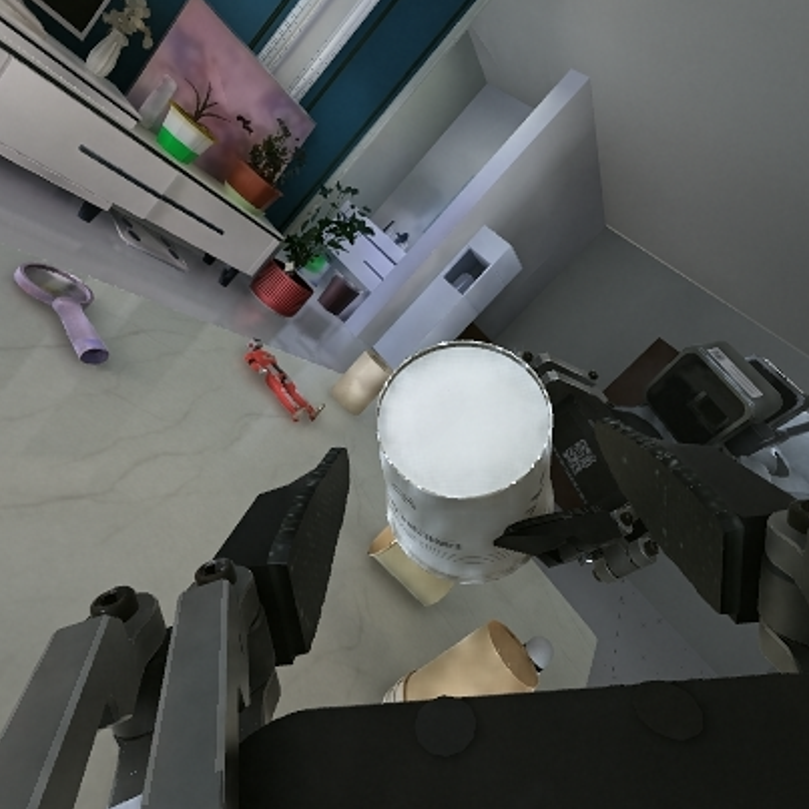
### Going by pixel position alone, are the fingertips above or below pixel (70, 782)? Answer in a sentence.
In the photo, the fingertips are above pixel (70, 782).

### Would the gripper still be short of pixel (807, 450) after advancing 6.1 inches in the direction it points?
yes

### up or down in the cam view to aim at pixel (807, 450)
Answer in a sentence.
For pointing at pixel (807, 450), the required shift in the wrist image is down.

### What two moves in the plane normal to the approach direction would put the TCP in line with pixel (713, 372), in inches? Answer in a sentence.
Centering the claw on pixel (713, 372) means moving it 4.6 inches right and 0.2 inches up.

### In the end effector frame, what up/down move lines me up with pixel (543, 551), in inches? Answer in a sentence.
In the gripper's own frame, pixel (543, 551)'s up/down displacement from the approach line is 1.9 inches down.

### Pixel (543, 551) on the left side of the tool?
no

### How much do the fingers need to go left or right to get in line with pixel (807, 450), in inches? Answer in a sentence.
Laterally, pixel (807, 450) lies away from the gripper tips by 11.8 inches right.

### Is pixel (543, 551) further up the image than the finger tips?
No.

